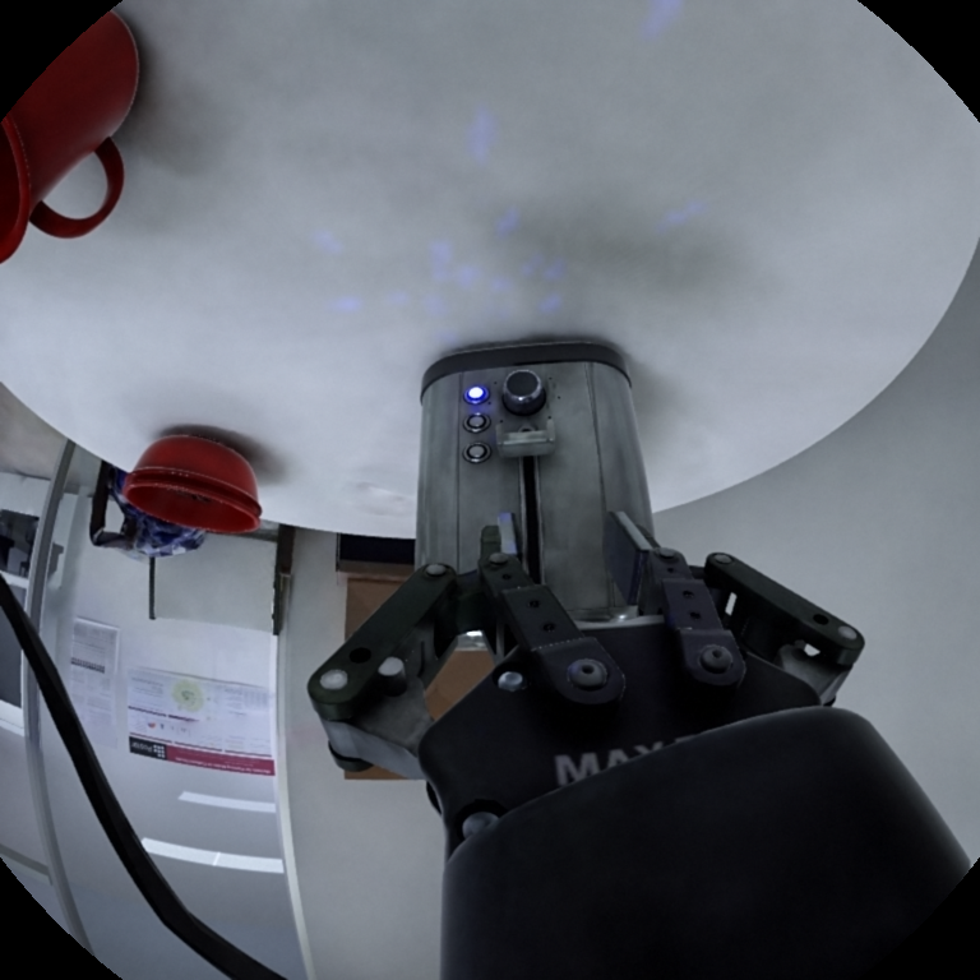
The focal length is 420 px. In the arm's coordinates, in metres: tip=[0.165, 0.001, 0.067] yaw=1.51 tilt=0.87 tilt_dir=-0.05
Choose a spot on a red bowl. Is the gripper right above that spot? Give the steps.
Red bowl: at (231, 513)
Going straight down, the gripper lands at: (534, 285)
Error right in the picture ≈ -0.336 m
Error up in the picture ≈ -0.266 m
Picture right, in the arm's axes = (cos(yaw), sin(yaw)) = (cos(1.51), sin(1.51)) = (0.061, 0.998)
Picture up, in the arm's axes = (-sin(yaw), cos(yaw)) = (-0.998, 0.061)
Move = error right · picture right + error up · picture up = -0.336 · (0.061, 0.998) + (-0.266) · (-0.998, 0.061) = (0.245, -0.352) m
New position = tip + move = (0.165, 0.001) + (0.245, -0.352) = (0.410, -0.351) m
Length of the move = √(0.245² + (-0.352)²) = 0.429 m
Lined up (within 0.02 m)? 0.429 ≥ 0.02, so no
